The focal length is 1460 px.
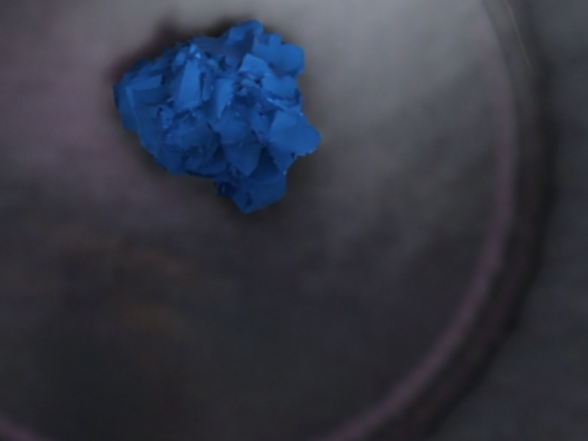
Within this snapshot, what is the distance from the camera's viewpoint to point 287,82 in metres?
0.36

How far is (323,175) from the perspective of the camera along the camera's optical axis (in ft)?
1.26

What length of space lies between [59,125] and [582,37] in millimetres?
131

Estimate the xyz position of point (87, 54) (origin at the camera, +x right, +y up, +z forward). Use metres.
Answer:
(-0.053, 0.043, 0.375)

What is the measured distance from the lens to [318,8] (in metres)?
0.39

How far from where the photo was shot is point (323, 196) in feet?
1.25

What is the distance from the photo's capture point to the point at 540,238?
388 millimetres

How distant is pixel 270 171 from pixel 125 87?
4.2cm

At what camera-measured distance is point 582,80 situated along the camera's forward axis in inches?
14.49

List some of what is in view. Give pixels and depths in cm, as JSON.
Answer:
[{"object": "blue crumpled paper", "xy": [246, 80], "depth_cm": 34.9}]

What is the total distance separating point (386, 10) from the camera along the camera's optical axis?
0.39 meters

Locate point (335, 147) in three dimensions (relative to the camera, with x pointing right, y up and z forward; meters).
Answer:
(0.011, 0.019, 0.384)

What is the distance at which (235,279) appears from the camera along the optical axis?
0.38 m

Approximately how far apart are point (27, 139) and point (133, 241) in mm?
38

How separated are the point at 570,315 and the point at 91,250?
0.12 metres
